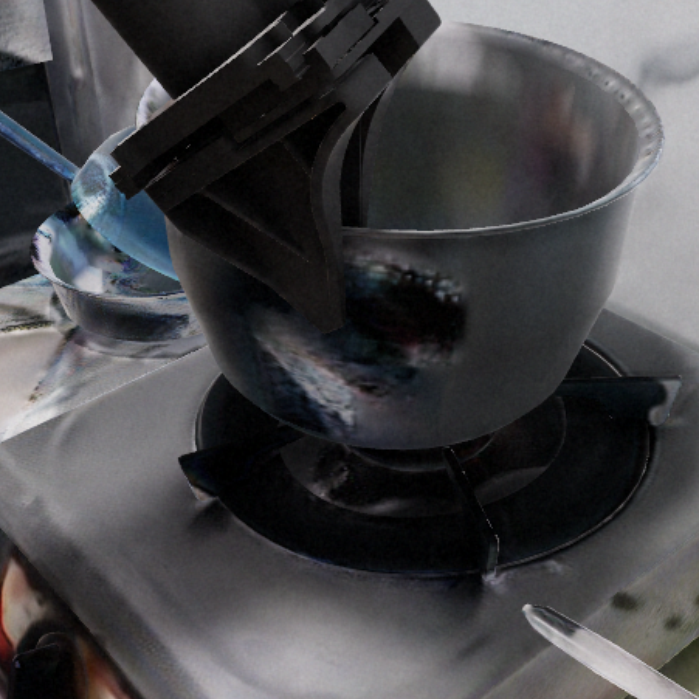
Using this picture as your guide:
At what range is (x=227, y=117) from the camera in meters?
0.360

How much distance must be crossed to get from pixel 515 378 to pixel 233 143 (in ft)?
0.536

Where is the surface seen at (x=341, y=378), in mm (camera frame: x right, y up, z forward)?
(-3, -11, 451)

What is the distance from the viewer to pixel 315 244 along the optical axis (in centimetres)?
40.3

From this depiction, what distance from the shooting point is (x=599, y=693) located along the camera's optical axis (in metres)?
0.503

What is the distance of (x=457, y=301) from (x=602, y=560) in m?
0.139

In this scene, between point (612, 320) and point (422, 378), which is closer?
point (422, 378)

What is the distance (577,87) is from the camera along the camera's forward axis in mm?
539

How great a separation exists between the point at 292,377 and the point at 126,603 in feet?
0.384

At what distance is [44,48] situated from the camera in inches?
44.02

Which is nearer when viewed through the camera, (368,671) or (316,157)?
(316,157)

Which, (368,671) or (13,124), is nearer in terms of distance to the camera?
(368,671)

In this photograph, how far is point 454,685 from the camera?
43.7 centimetres

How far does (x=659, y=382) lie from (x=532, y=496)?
0.085m

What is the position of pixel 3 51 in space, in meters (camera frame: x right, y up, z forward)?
(-0.325, 0.280, 1.096)

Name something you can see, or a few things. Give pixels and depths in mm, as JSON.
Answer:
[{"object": "stove pan support", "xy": [230, 462], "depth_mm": 525}]

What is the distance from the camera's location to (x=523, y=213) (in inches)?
23.10

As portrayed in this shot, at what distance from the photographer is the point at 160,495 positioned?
21.14 inches
